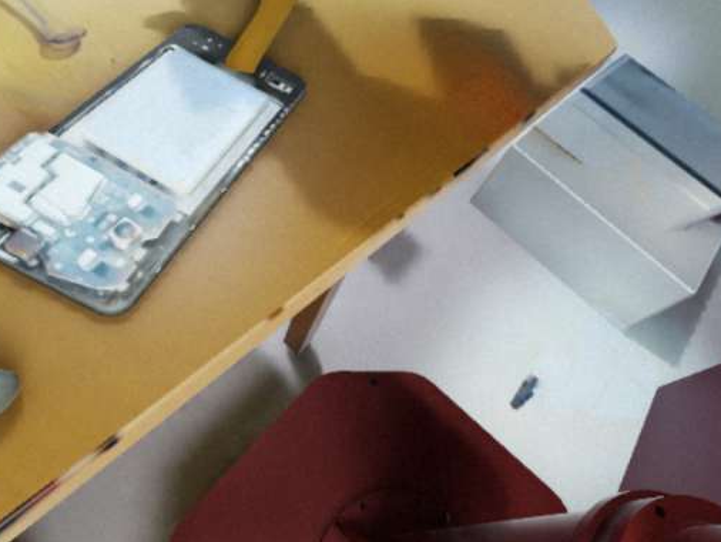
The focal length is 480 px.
Distance between the surface at (x=141, y=163) and the phone main circuit board at (x=79, y=190) please
A. 3 cm
B. 1 cm
A. 3 cm
camera to the phone battery at (x=183, y=124) distance pls
A. 21 cm
B. 12 cm
A. 21 cm
For this image, determine the depth of the surface at (x=485, y=441).
A. 18 cm
B. 38 cm
C. 81 cm
C. 81 cm
Compute the depth difference, the surface at (x=279, y=157) minus the surface at (x=141, y=163).
A. 4 cm
B. 1 cm
C. 2 cm
A. 4 cm
